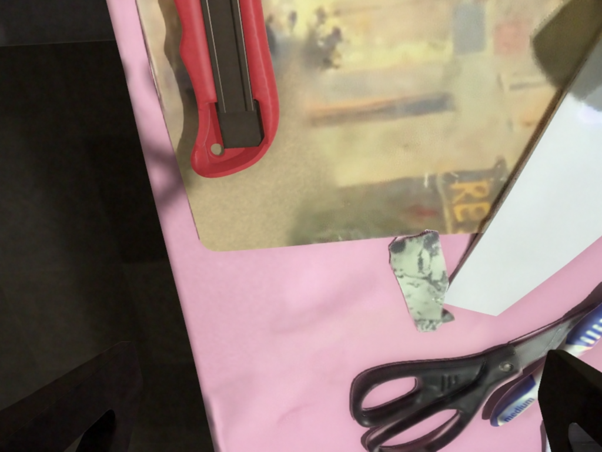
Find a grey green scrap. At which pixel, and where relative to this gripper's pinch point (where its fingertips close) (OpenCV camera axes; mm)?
(411, 254), offset (55, -15, 181)

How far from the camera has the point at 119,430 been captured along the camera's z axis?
0.11m

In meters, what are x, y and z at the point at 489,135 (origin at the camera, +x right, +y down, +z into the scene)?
(0.095, -0.045, 0.262)

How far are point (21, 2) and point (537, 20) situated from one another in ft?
2.36

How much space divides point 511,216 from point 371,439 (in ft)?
0.63

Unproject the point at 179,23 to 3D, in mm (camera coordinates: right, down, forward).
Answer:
(-56, -94, 241)

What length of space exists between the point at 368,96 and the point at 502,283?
0.14 metres

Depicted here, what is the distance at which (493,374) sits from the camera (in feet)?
1.10

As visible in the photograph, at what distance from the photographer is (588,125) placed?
25.4cm

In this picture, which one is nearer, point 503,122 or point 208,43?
point 208,43

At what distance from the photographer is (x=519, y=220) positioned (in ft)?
0.92

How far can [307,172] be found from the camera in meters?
0.28

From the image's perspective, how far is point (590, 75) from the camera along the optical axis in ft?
0.80

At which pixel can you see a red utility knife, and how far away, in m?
(224, 100), 0.240 m

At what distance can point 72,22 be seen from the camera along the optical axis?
0.73 meters

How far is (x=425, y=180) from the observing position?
0.904 ft

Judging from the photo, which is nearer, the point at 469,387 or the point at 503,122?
the point at 503,122

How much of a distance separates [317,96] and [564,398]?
18.7 cm

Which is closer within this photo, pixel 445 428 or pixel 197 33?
pixel 197 33

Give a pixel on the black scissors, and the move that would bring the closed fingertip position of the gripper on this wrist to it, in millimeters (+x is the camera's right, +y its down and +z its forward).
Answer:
(472, 392), offset (106, 78, 227)
